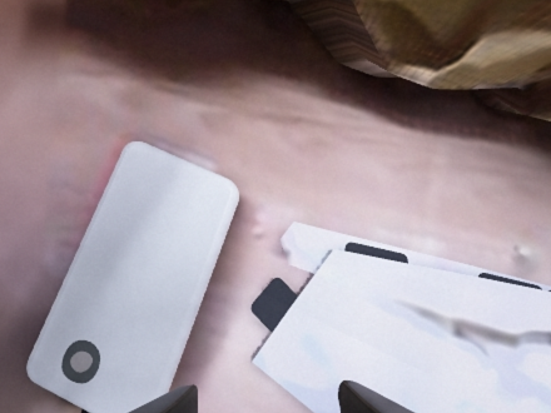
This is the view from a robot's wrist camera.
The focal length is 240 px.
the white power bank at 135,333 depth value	13 cm
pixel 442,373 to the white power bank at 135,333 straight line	18 cm
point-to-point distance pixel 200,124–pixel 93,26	12 cm
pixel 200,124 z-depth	17 cm
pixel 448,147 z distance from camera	17 cm
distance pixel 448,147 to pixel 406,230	7 cm
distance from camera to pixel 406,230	16 cm
